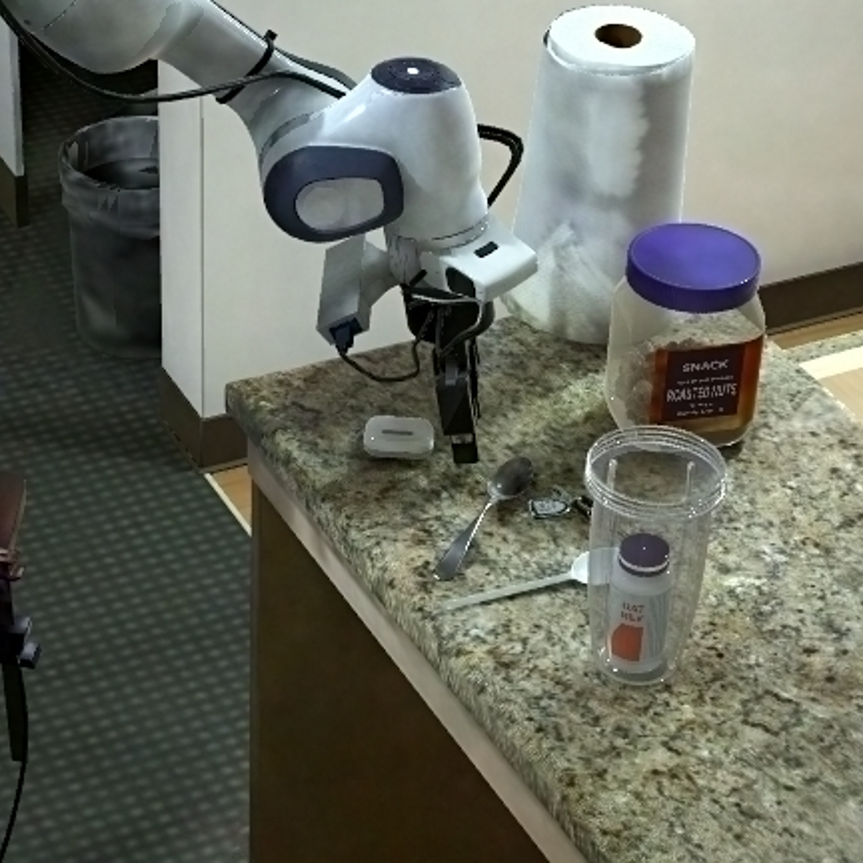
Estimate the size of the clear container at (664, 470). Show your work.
Physical span ≈ 19.9 cm
Opposite edges: (655, 426), (655, 682)
Span in pixels = 682 - 426 = 256 px
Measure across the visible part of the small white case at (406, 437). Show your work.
Physical span ≈ 6.0 cm
Opposite edges: (363, 435), (433, 439)
Span in pixels = √((433 - 363)² + (439 - 435)²) = 70 px
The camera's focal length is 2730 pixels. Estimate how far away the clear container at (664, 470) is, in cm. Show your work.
Distance from the camera = focal length · physical span / span in pixels = 2730 · 19.9 / 256 = 212.2 cm
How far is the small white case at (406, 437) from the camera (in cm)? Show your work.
Distance from the camera = focal length · physical span / span in pixels = 2730 · 6.0 / 70 = 234.0 cm
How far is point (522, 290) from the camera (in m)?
2.528
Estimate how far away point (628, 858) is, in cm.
195.0
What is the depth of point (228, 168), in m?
3.742
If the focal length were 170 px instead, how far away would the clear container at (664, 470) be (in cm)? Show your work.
Distance from the camera = focal length · physical span / span in pixels = 170 · 19.9 / 256 = 13.2 cm
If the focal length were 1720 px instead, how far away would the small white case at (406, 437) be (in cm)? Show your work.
Distance from the camera = focal length · physical span / span in pixels = 1720 · 6.0 / 70 = 147.4 cm
